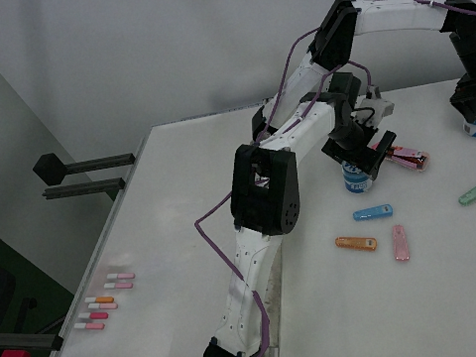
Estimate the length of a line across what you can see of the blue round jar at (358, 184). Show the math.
Real size ~ 6.4 cm
Endpoints: (344, 183), (371, 185)
Apparent size = sqrt((371 - 344)**2 + (185 - 183)**2) = 27 px
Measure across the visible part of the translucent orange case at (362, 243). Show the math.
Real size ~ 7.9 cm
Endpoints: (338, 242), (376, 245)
Apparent size = sqrt((376 - 338)**2 + (245 - 242)**2) = 38 px
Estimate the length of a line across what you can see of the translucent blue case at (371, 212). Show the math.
Real size ~ 8.1 cm
Endpoints: (356, 216), (392, 209)
Apparent size = sqrt((392 - 356)**2 + (216 - 209)**2) = 37 px
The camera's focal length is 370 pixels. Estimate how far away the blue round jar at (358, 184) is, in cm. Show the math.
Depth = focal length * real size / apparent size = 370 * 6.4 / 27 = 87.7 cm
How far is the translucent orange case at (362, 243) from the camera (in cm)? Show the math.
Depth = focal length * real size / apparent size = 370 * 7.9 / 38 = 76.9 cm
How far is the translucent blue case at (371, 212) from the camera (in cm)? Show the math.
Depth = focal length * real size / apparent size = 370 * 8.1 / 37 = 81.0 cm
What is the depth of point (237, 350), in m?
0.562
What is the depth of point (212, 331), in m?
0.797
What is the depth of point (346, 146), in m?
0.795
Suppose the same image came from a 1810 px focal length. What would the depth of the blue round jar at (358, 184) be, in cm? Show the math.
Depth = focal length * real size / apparent size = 1810 * 6.4 / 27 = 429.0 cm
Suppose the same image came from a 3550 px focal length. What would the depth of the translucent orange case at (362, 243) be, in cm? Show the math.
Depth = focal length * real size / apparent size = 3550 * 7.9 / 38 = 738.0 cm
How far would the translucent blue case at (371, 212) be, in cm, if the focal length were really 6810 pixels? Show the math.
Depth = focal length * real size / apparent size = 6810 * 8.1 / 37 = 1490.8 cm
